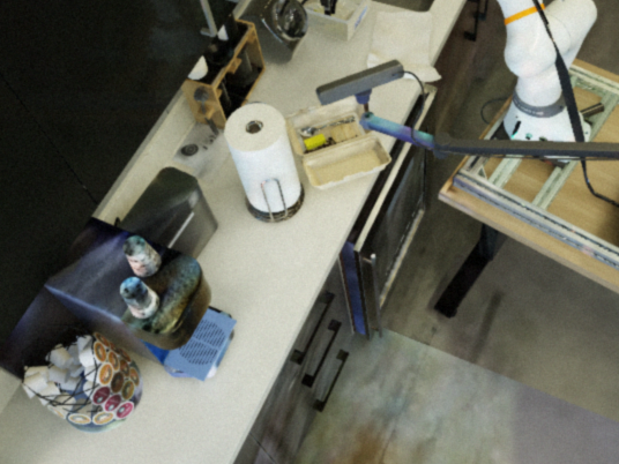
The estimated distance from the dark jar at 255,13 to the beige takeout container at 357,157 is 0.53 metres.
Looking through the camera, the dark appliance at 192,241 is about 1.87 metres away.
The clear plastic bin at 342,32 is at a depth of 2.19 metres.
